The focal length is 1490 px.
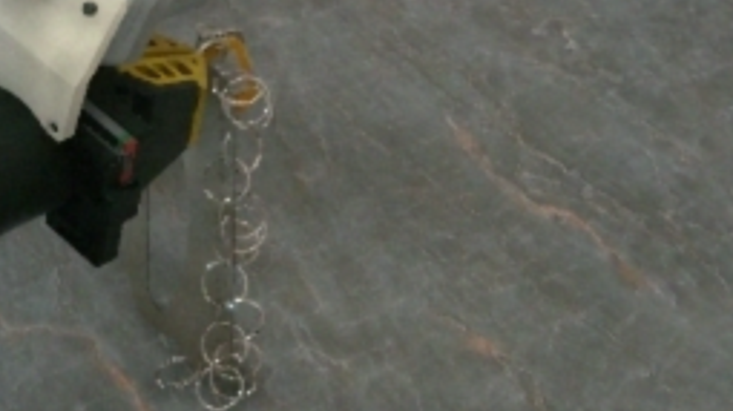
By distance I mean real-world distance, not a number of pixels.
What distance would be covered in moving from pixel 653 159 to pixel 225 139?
296 mm

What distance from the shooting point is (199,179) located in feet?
2.34

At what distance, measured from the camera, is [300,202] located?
2.734 ft

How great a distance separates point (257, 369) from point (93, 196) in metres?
0.15

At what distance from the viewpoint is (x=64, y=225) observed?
62.9 centimetres

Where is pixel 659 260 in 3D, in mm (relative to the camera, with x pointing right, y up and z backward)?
(160, -30, -808)

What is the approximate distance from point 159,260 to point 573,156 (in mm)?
250

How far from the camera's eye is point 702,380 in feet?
2.44

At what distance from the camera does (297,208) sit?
0.83m

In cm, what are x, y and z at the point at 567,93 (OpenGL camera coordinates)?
(12.5, 6.9, -91.7)

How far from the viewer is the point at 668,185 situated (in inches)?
33.66

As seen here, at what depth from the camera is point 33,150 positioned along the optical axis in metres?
0.59

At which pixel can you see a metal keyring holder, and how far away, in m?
(202, 285), 0.710 m

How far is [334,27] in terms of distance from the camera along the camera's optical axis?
37.84 inches

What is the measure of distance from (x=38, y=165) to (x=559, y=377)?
0.942 ft
